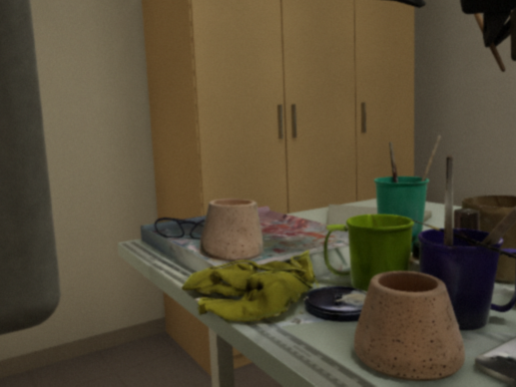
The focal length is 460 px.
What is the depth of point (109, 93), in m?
2.080
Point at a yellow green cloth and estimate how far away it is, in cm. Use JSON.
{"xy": [277, 291], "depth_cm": 54.6}
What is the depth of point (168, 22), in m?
1.867
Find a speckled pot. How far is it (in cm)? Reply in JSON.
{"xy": [412, 303], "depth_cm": 40.7}
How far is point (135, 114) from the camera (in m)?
2.149
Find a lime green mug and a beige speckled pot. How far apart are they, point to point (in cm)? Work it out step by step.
Lime green mug: at (392, 251), depth ≈ 59.2 cm
Beige speckled pot: at (223, 239), depth ≈ 74.5 cm
Difference in the image plane ≈ 22.3 cm
Depth difference = 74.5 - 59.2 = 15.3 cm
Straight-line distance = sqrt(difference in the image plane^2 + depth difference^2) = sqrt(22.3^2 + 15.3^2) = 27.0 cm
